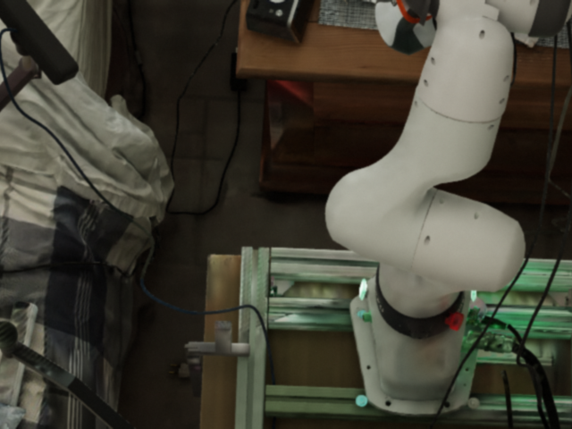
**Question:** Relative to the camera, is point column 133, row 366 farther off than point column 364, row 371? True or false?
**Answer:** True.

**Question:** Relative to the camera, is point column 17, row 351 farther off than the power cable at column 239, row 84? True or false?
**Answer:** False.

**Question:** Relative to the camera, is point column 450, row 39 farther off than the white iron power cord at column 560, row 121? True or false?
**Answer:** False.

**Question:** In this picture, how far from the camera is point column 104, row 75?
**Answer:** About 4.14 meters from the camera.

